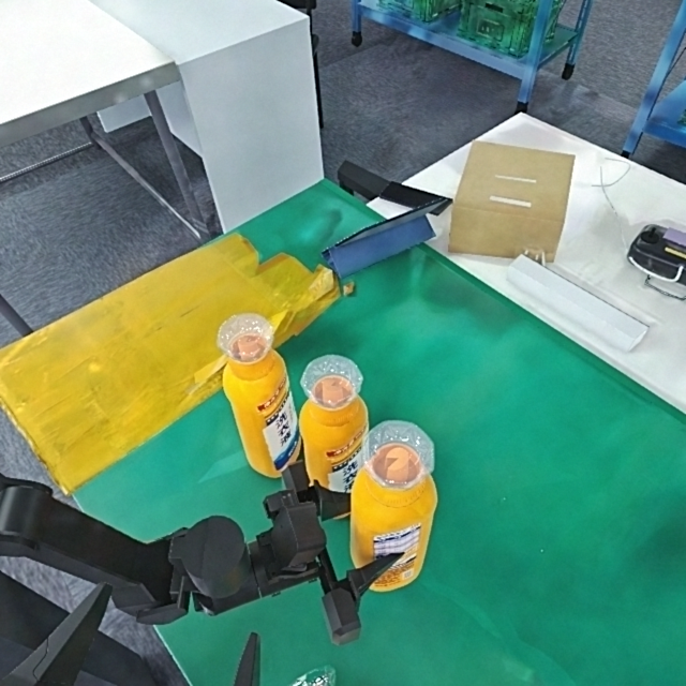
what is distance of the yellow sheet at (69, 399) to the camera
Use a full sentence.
The distance from the camera to the yellow sheet at (69, 399) is 949 mm.

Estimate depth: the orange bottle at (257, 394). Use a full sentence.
The camera depth at the orange bottle at (257, 394) is 674 mm.

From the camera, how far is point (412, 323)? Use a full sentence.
Relative to the camera, point (412, 323) sits at a depth of 1035 mm.

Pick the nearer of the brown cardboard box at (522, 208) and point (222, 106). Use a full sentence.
Comparing how far the brown cardboard box at (522, 208) and point (222, 106) are from the camera, the nearer is the brown cardboard box at (522, 208).

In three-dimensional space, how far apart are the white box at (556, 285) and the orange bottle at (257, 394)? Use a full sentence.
From the white box at (556, 285) to the orange bottle at (257, 394) it is 651 mm.

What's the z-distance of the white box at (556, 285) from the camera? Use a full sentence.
The camera is separated from the white box at (556, 285) by 1048 mm.

